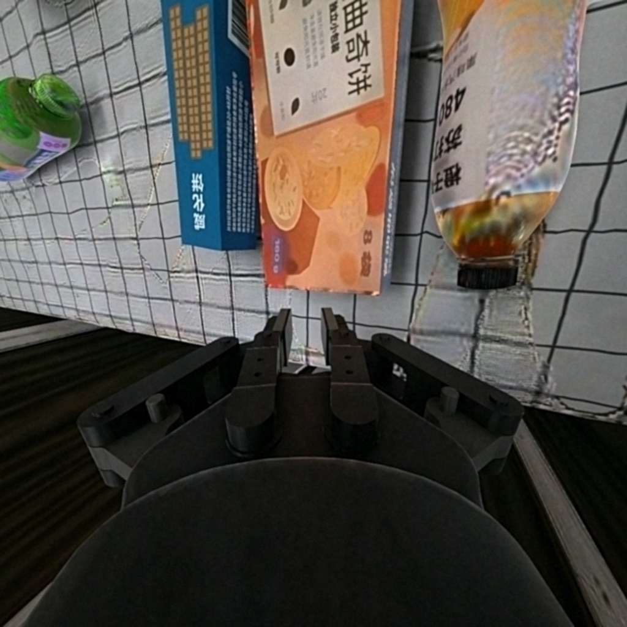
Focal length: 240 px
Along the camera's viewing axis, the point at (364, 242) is fifteen centimetres out.
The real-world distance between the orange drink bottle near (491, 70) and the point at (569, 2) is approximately three centimetres.
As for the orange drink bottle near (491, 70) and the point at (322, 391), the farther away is the orange drink bottle near (491, 70).
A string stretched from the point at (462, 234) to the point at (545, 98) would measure six centimetres.
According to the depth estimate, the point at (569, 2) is nine centimetres from the camera.
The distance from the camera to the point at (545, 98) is ten centimetres.
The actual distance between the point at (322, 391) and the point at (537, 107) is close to fourteen centimetres.
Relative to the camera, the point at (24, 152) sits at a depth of twenty-eight centimetres.
